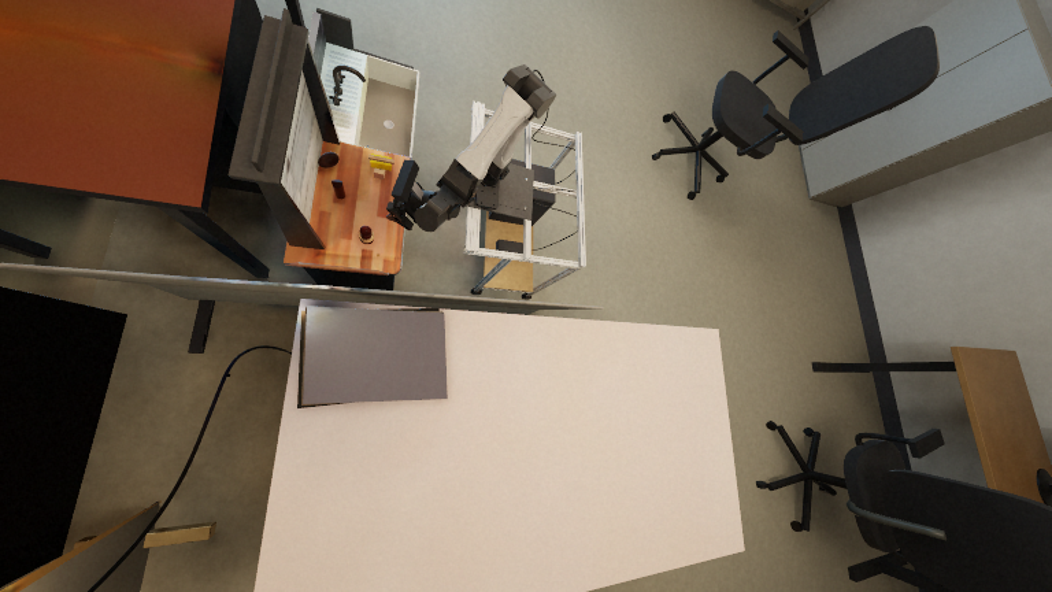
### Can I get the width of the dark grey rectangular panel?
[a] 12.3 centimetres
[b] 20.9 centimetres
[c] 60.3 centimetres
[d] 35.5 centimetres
[b] 20.9 centimetres

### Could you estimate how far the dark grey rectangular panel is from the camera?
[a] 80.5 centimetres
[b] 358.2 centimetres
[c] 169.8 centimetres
[a] 80.5 centimetres

